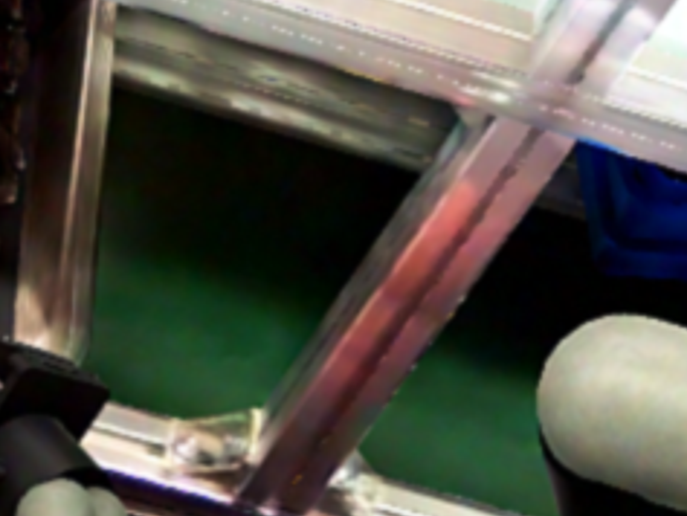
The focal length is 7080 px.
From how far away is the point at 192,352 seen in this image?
3748mm

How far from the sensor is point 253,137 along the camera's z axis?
3834 millimetres

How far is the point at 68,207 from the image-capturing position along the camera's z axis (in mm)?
3693

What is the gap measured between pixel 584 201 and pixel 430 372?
0.14 m

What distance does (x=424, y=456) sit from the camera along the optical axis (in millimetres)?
3765

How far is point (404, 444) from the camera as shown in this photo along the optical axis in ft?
12.35

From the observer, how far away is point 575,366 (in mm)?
3327

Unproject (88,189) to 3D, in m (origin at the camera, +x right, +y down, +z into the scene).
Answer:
(-0.133, -0.036, 3.689)

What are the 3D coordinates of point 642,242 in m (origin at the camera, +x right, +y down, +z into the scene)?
(0.160, -0.009, 3.799)

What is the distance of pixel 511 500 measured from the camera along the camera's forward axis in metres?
3.77

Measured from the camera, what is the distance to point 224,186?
3.81 metres

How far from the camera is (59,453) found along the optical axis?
3.44 meters

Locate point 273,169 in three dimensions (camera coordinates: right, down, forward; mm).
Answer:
(-38, -48, 3828)
